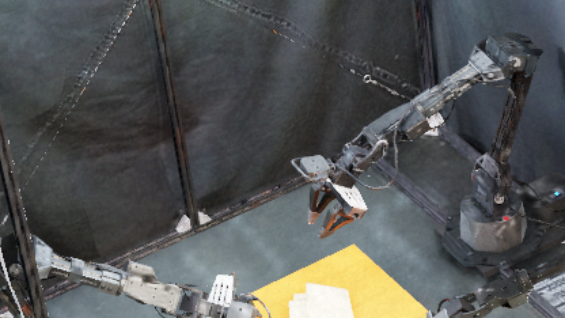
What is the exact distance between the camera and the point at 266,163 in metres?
4.88

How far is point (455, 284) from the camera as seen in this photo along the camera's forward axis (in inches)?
181.15

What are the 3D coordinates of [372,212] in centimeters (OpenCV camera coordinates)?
(19.0, 11.3, 482.2)

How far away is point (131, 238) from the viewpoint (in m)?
4.79

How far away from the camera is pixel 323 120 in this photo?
4.92 meters

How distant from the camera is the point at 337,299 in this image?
4.41 metres

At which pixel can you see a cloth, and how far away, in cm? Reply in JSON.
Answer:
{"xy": [315, 310], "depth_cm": 435.4}

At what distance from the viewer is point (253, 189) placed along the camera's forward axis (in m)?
4.90

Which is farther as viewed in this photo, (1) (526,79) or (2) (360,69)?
(2) (360,69)

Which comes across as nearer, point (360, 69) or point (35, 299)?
point (35, 299)

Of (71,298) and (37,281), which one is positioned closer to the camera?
(37,281)

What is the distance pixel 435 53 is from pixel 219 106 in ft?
1.67

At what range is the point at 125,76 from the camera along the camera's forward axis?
15.016 feet

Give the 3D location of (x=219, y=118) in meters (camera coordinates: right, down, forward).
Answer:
(-0.132, -0.084, 4.779)

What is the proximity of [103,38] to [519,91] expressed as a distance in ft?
2.69

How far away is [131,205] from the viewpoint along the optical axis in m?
4.76

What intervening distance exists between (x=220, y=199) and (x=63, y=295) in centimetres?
40.5

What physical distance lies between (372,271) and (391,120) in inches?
12.55
